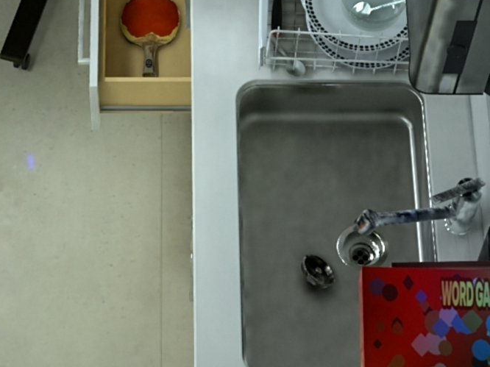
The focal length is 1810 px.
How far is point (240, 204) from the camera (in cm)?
396.1
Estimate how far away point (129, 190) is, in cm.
493.2
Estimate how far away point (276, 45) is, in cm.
401.7
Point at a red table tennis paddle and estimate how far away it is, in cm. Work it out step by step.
Position in the image: (146, 26)
Opposite edges: (123, 34), (176, 34)
Apparent span = 176 − 123 = 53 px
True span ≈ 13.4 cm
Depth = focal length × true span ÷ apparent span = 1810 × 13.4 ÷ 53 = 457.6 cm
